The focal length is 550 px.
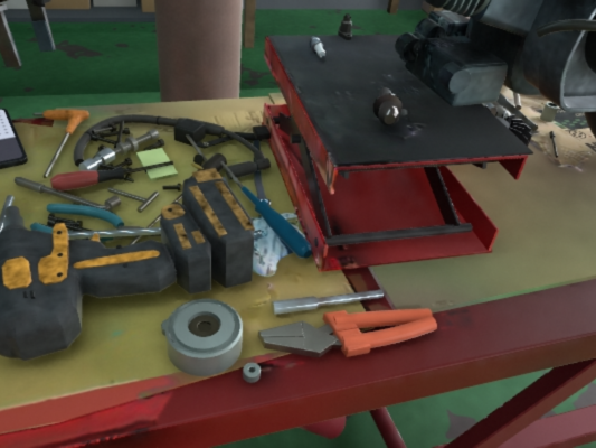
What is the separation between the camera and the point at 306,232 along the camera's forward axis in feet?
2.249

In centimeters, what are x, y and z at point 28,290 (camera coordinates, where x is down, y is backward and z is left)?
(6.1, -50.0, 24.7)

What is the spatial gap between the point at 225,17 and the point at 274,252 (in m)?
0.615

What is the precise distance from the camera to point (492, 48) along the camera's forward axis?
2.230 ft

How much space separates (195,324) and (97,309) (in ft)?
0.381

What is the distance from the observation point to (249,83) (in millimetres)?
2554

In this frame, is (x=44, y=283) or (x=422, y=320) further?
(x=422, y=320)

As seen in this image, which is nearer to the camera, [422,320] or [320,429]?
[422,320]

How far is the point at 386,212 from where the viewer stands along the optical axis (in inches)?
28.92

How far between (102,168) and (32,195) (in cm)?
9.7

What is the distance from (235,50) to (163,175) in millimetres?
484

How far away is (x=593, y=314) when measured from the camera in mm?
640

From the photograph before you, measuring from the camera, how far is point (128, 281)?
0.550 metres

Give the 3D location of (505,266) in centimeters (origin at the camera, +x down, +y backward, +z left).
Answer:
(5.1, -68.0, -25.4)

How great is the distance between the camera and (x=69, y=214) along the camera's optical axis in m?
0.686

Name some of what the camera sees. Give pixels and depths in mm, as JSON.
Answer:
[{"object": "thick grey ring", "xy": [209, 323], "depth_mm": 536}, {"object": "red scissor jack", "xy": [396, 211], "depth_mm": 739}, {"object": "cordless drill", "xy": [215, 239], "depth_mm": 572}, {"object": "orange pliers", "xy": [348, 332], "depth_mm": 561}]

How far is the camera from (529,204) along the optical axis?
79.0 centimetres
